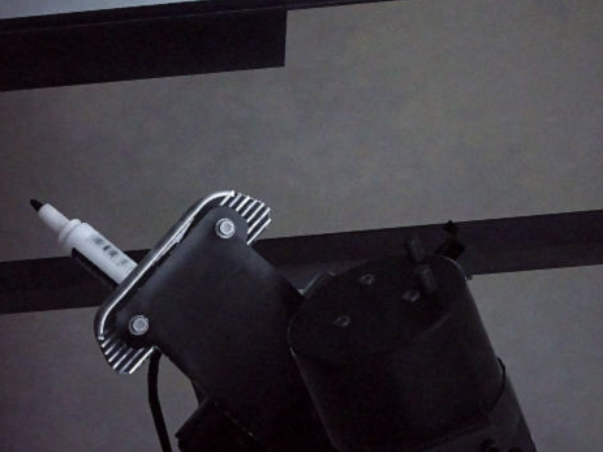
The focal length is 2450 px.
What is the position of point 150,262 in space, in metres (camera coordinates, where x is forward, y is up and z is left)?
(0.860, -0.013, 0.053)

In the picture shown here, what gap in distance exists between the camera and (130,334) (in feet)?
2.803

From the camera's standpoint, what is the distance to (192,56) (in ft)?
3.777

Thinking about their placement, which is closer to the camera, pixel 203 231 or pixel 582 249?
pixel 203 231

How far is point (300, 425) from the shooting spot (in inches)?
34.24

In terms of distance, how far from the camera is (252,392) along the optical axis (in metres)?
0.868

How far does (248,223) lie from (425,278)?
106 millimetres

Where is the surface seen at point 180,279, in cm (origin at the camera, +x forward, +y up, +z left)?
(85.8, -1.9, 4.2)

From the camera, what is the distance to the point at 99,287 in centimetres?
150.6

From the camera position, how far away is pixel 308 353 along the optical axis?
2.550ft

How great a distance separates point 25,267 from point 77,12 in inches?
14.96

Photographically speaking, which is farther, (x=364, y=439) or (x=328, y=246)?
(x=328, y=246)

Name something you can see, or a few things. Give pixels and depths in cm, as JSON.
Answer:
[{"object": "marker pen", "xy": [104, 254], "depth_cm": 99.8}]

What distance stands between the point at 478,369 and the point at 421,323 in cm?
2.8

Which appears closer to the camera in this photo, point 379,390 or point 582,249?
point 379,390

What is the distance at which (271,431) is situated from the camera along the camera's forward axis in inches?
34.46

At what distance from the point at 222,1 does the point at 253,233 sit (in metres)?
0.302

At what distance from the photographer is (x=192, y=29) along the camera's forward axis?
1.161m
